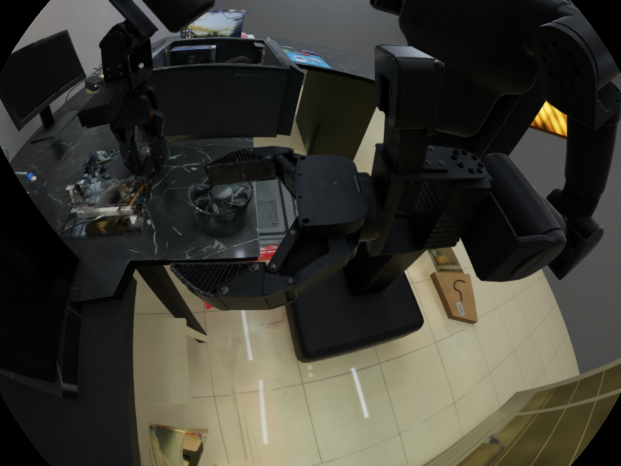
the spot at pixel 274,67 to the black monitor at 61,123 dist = 748 mm.
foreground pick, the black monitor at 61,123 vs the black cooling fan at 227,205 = The black cooling fan.
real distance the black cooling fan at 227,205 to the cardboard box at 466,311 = 1613 mm.
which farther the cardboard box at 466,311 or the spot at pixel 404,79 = The cardboard box at 466,311.
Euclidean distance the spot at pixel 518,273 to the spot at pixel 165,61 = 933 mm.
